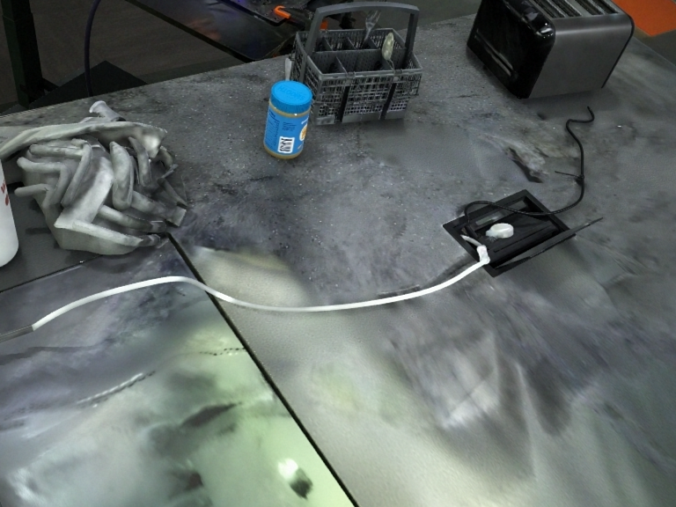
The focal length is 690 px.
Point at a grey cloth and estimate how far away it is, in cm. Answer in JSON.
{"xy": [93, 197], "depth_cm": 102.1}
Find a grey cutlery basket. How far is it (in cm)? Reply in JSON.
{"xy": [317, 70], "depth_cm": 128.0}
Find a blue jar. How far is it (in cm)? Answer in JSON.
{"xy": [288, 133], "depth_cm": 122.6}
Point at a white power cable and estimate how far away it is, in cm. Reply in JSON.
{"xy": [6, 336], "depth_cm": 89.0}
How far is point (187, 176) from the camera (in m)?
1.196
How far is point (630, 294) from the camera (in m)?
1.211
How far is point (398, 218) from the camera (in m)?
1.227
